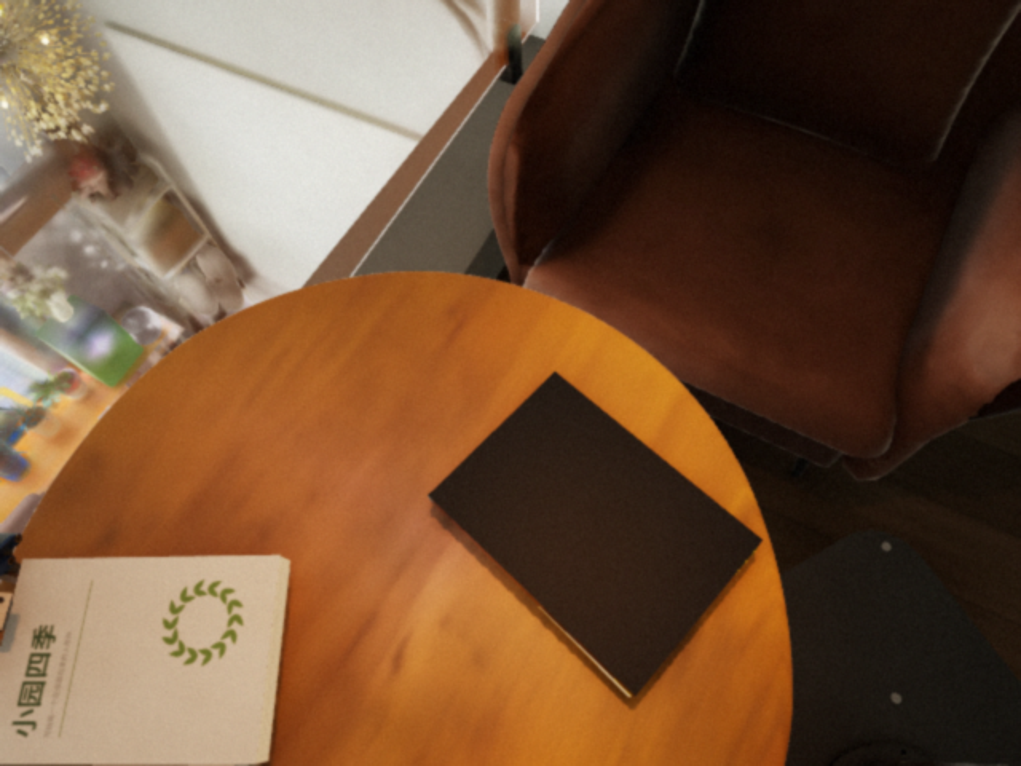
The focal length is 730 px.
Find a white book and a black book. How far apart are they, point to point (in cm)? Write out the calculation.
White book: at (85, 623), depth ~ 57.7 cm
Black book: at (611, 540), depth ~ 61.5 cm
Offset across the image ~ 42.5 cm
Depth offset = 61.5 - 57.7 = 3.8 cm
Distance = sqrt(offset across the image**2 + depth offset**2) = sqrt(42.5**2 + 3.8**2) = 42.7 cm
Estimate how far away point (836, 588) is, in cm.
96.2
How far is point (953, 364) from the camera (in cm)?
96.9
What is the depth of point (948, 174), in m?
1.220
